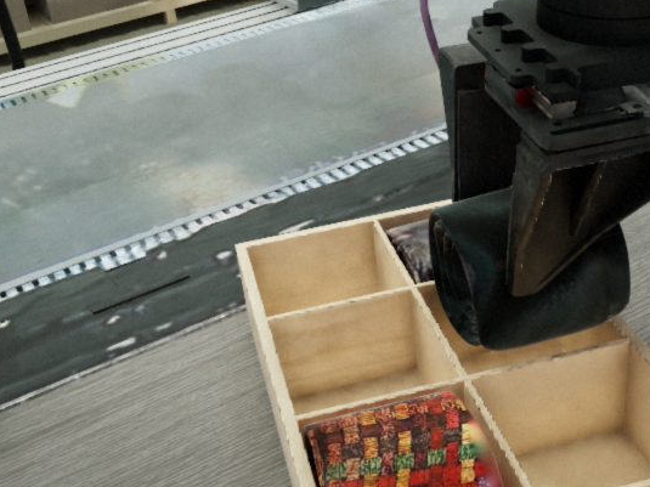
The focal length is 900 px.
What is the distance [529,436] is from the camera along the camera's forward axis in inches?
16.23

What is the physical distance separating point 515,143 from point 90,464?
10.21 inches

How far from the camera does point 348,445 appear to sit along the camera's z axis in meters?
0.34

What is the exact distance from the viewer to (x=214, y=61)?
3.106 feet

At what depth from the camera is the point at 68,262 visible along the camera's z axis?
619mm

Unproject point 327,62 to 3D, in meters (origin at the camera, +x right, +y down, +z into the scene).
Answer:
(0.002, -0.182, 0.904)

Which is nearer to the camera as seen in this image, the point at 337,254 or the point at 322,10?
the point at 337,254

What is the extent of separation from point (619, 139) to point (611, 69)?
0.085ft

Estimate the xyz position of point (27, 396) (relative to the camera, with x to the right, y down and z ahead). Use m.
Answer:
(-0.164, 0.085, 0.498)

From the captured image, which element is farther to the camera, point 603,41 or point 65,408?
point 65,408

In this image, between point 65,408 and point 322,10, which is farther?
point 322,10

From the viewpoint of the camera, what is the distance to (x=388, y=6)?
1.04 metres

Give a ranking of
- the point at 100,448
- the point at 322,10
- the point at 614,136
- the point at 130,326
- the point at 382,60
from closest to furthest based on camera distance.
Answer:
the point at 614,136, the point at 100,448, the point at 130,326, the point at 382,60, the point at 322,10

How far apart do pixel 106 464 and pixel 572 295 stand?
0.787ft

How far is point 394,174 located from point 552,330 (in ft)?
0.97

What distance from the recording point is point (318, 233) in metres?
0.51

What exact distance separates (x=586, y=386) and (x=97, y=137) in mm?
536

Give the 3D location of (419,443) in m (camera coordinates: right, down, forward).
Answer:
(0.035, 0.075, 0.338)

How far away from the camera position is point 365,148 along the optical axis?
722 mm

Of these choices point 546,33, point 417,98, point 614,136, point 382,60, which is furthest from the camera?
point 382,60

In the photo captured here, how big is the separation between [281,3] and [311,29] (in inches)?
4.54

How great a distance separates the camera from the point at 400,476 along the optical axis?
1.077ft

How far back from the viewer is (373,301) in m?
0.45
